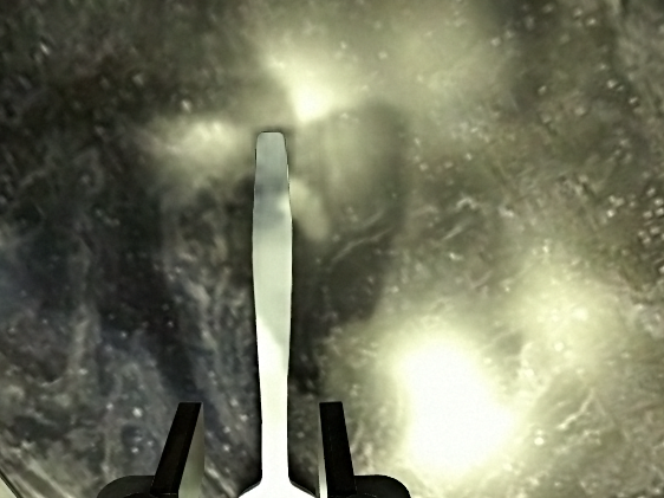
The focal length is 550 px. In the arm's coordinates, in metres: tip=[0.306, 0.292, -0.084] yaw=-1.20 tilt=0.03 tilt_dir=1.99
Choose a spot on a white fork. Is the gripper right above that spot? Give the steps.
White fork: pixel (266, 247)
Where the gripper would land: (264, 416)
Offset right in the image ≈ 0.001 m
Offset up in the image ≈ 0.050 m
Image right, in the arm's axes = (cos(yaw), sin(yaw)) = (cos(-1.20), sin(-1.20)) = (0.362, -0.932)
Image up, in the arm's axes = (-sin(yaw), cos(yaw)) = (0.932, 0.362)
Move = offset right × image right + offset up × image up = 0.001 × (0.362, -0.932) + 0.050 × (0.932, 0.362) = (0.047, 0.017) m
Goal = tip + move = (0.306, 0.292) + (0.047, 0.017) = (0.353, 0.309) m
Distance to move = √(0.047² + 0.017²) = 0.050 m
Lined up (within 0.02 m)? 0.050 ≥ 0.02, so no
